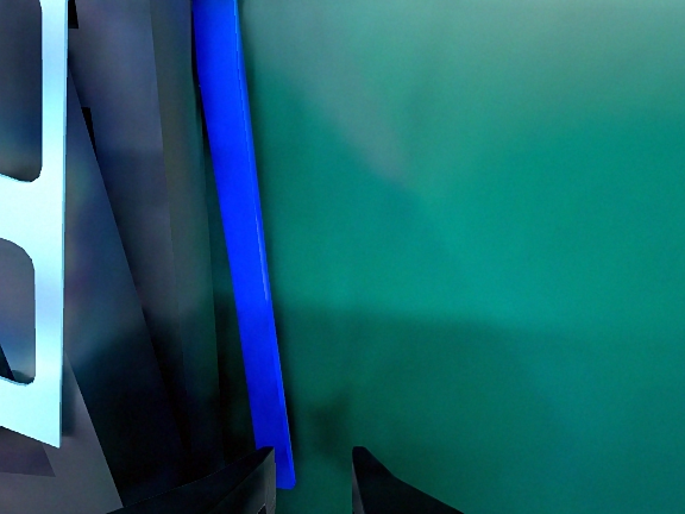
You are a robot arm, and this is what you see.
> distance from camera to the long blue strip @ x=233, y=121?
Approx. 12.8cm.
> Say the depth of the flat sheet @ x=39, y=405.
Approx. 11.5cm.
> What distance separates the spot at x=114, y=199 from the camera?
Approx. 12.7cm.
